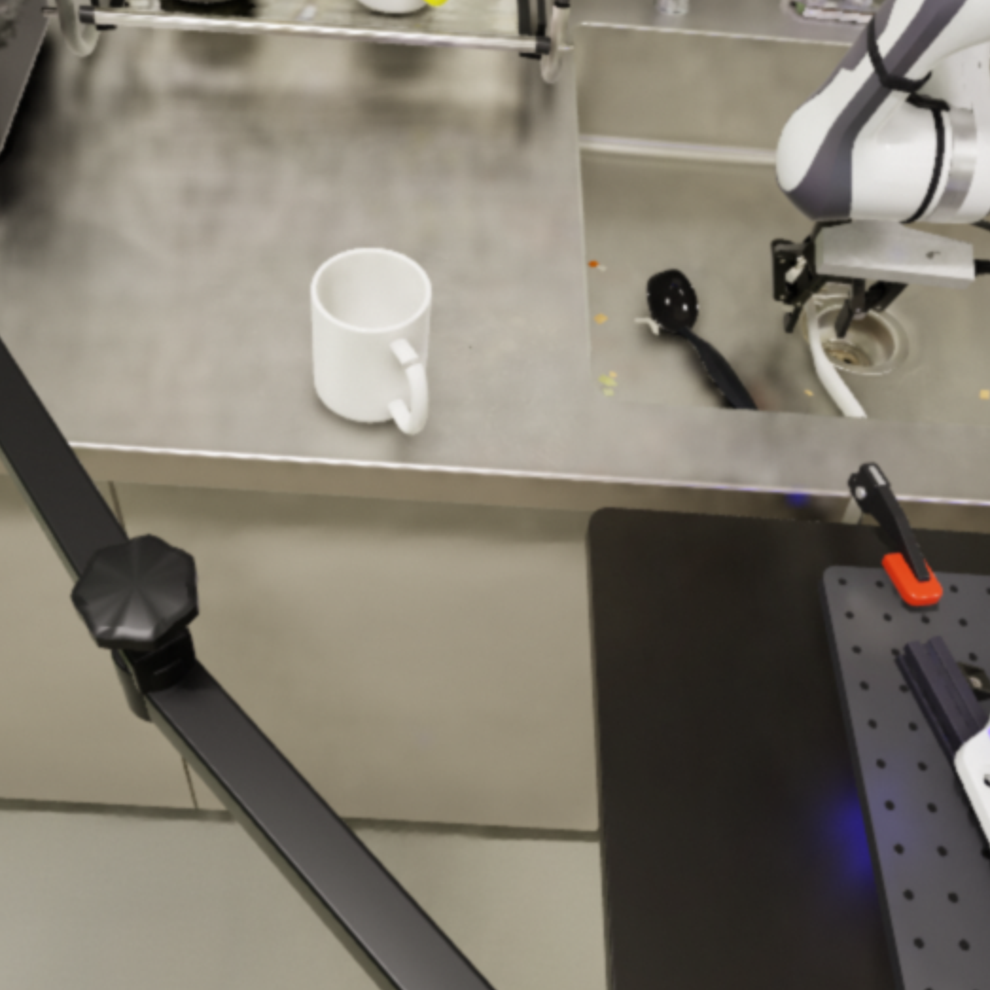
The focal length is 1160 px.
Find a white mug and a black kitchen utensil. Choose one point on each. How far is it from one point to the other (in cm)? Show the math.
White mug: pixel (373, 296), depth ≈ 87.2 cm
Black kitchen utensil: pixel (671, 309), depth ≈ 119.4 cm
Difference in the image plane ≈ 28.1 cm
Depth difference = 119.4 - 87.2 = 32.2 cm
Total distance = √(difference in the image plane² + depth difference²) = √(28.1² + 32.2²) = 42.7 cm
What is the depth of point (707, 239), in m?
1.284
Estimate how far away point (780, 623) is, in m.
0.771
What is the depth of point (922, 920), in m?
0.641
